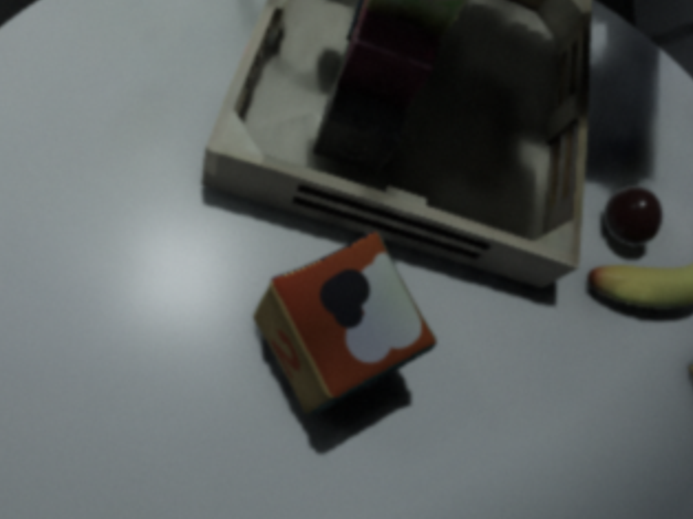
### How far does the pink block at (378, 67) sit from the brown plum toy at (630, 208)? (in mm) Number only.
249

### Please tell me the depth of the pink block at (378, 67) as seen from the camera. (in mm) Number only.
404

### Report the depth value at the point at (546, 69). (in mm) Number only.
564

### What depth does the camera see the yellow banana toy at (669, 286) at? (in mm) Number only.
483

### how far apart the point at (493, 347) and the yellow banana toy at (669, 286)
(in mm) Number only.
166

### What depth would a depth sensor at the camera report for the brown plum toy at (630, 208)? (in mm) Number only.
494

